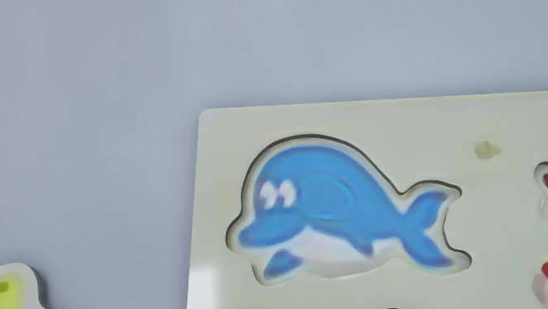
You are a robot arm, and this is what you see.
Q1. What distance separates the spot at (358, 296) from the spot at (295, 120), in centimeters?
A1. 6.4 cm.

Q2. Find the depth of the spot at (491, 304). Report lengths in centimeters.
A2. 13.4 cm.

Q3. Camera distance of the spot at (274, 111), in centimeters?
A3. 17.0 cm.

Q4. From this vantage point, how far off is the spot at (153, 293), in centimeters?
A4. 15.4 cm.

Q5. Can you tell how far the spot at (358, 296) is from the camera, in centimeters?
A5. 14.0 cm.

